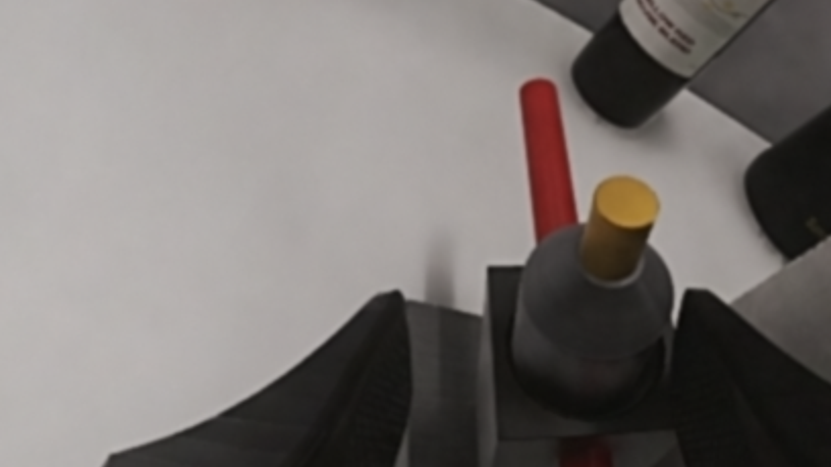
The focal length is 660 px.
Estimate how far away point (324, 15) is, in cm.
30.7
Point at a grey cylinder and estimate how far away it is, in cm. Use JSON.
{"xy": [587, 325], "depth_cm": 10.7}
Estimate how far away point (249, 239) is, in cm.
22.3
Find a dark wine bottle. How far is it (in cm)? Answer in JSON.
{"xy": [640, 80], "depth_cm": 35.6}
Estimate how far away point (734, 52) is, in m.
0.443
